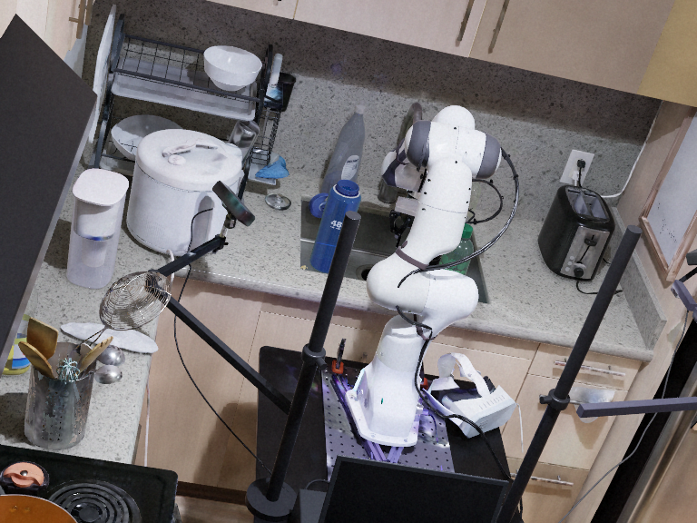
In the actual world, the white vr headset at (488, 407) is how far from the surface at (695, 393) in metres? 0.60
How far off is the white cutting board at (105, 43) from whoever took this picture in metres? 2.87
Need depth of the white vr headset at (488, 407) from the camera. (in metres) 2.70
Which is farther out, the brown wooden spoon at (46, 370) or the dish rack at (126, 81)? dish rack
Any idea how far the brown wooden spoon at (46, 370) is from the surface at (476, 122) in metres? 1.65
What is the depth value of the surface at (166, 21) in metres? 3.11
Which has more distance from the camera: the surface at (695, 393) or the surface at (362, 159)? surface at (362, 159)
